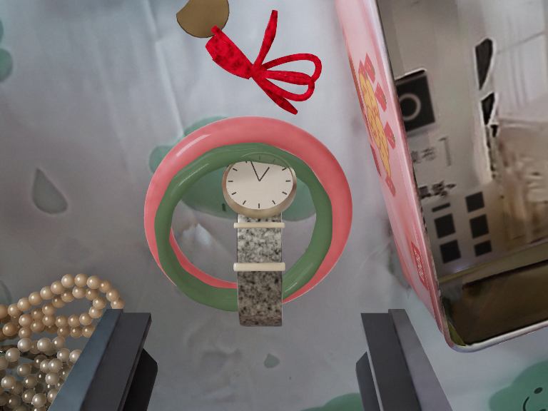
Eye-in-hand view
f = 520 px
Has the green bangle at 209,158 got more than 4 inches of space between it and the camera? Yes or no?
yes
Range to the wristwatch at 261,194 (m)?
roughly 0.186 meters
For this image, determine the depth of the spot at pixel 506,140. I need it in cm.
roughly 22.5 centimeters
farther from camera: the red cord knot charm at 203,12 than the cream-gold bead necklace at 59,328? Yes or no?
no
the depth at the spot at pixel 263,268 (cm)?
roughly 18.3 centimeters
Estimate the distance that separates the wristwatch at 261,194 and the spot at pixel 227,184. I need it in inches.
roughly 0.5 inches
